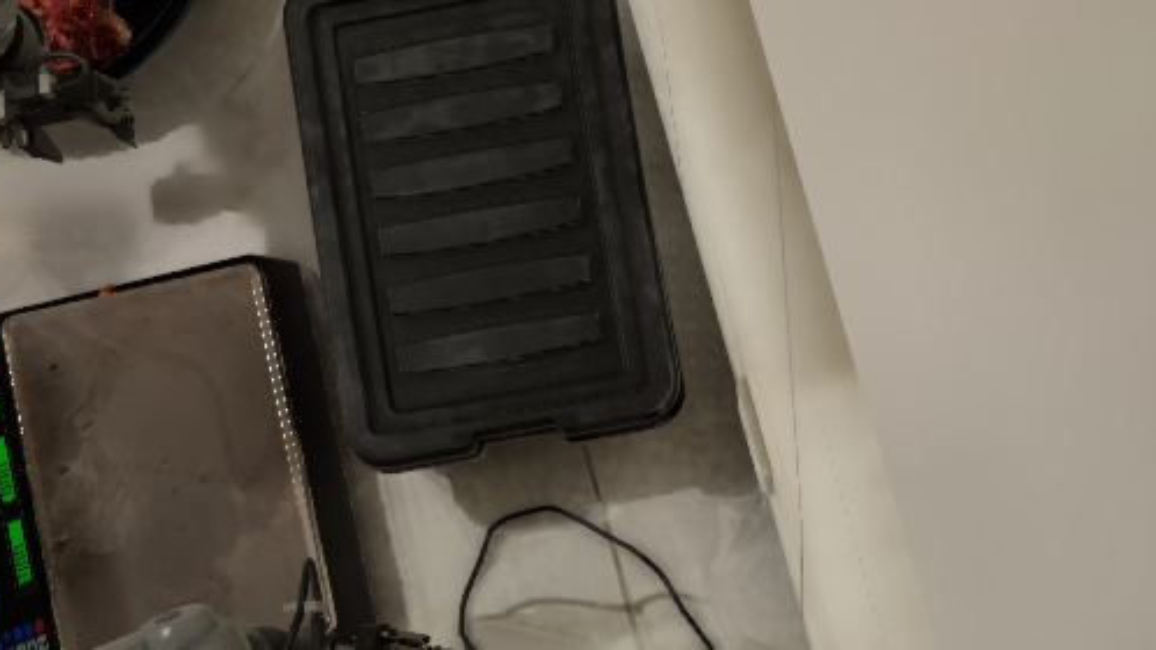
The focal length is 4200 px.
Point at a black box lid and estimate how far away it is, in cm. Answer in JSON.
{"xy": [416, 191], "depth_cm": 344.0}
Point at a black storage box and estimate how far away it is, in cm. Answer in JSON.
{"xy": [574, 442], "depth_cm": 339.5}
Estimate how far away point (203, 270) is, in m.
3.50
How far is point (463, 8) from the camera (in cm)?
347.6
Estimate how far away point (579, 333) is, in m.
3.40
